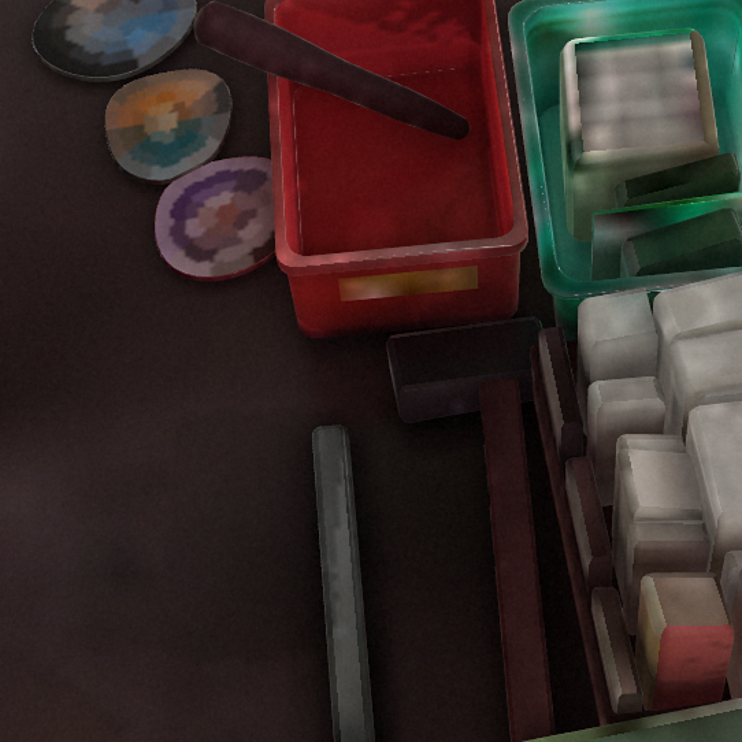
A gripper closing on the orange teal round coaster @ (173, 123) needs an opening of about 6 cm.
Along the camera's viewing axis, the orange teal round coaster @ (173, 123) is 77 cm out.
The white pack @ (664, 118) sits 66 cm from the camera.
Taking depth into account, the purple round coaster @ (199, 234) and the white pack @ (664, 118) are 20 cm apart.
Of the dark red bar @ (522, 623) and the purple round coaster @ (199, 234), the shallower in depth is the dark red bar.
